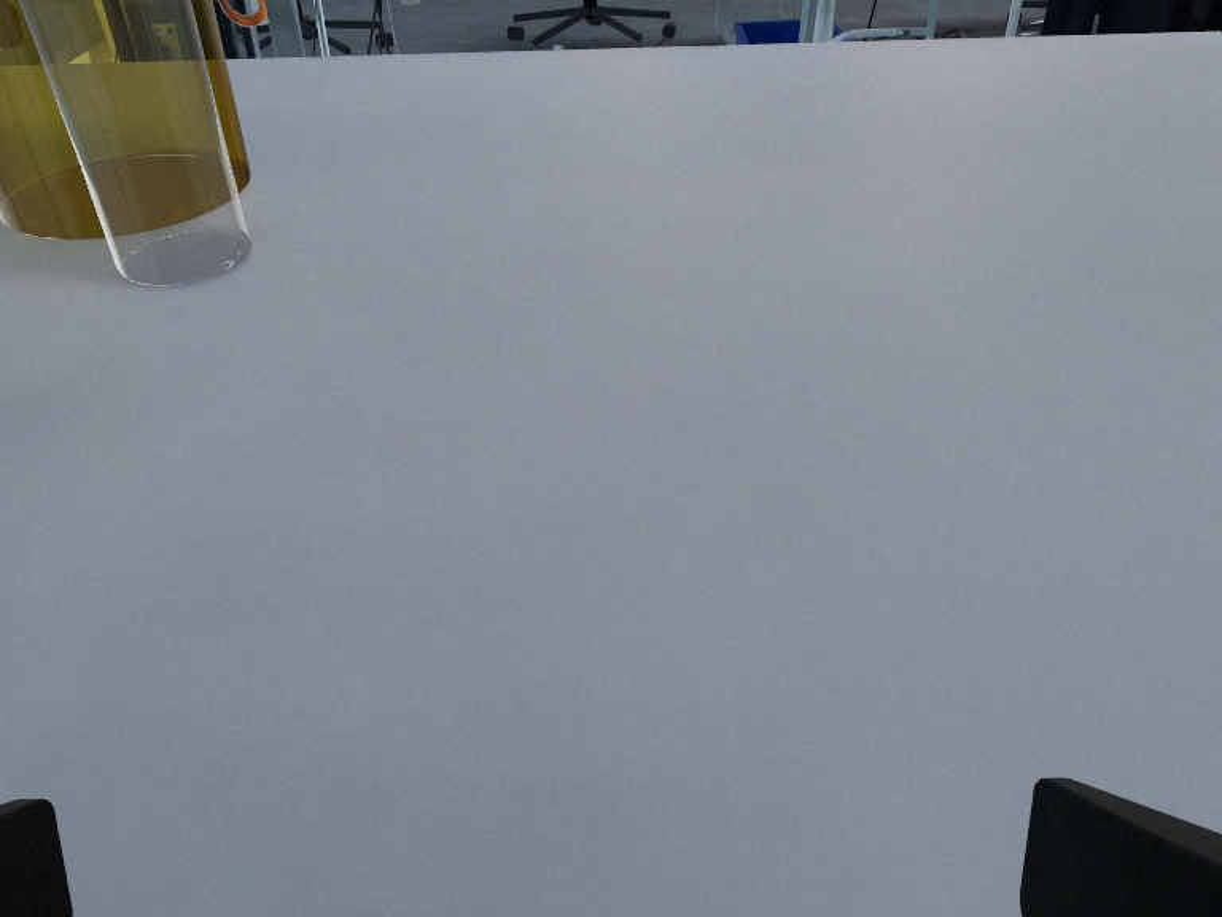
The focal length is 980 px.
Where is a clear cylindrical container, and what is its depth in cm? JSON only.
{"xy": [183, 204], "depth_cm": 45.5}
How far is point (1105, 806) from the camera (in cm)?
7.6
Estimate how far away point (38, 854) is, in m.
0.09
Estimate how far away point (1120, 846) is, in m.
0.07
